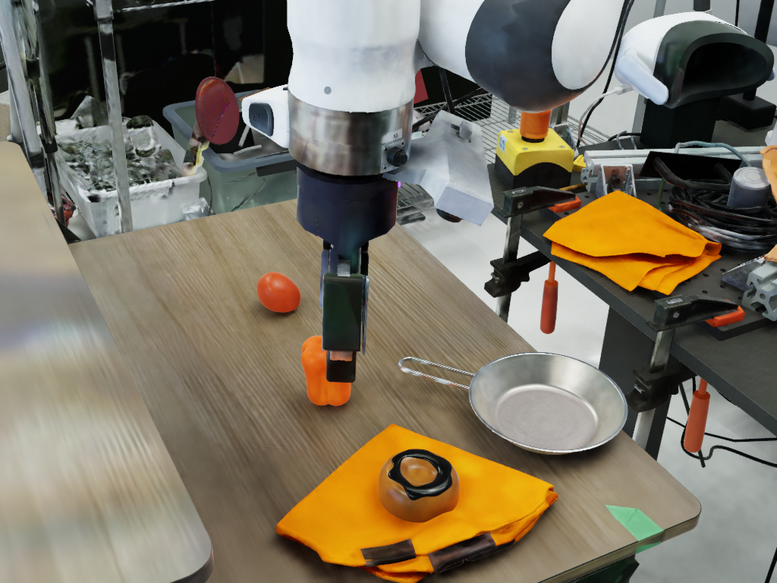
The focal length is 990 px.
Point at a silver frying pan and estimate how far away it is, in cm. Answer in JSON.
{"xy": [555, 421], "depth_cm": 87.0}
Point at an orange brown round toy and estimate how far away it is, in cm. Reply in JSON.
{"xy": [428, 488], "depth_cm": 73.2}
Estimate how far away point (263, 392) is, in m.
0.892
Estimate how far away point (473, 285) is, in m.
2.404
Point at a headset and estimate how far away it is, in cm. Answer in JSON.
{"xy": [736, 64], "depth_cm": 133.6}
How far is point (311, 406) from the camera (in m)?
0.878
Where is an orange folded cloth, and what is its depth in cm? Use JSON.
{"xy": [635, 252], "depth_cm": 106.4}
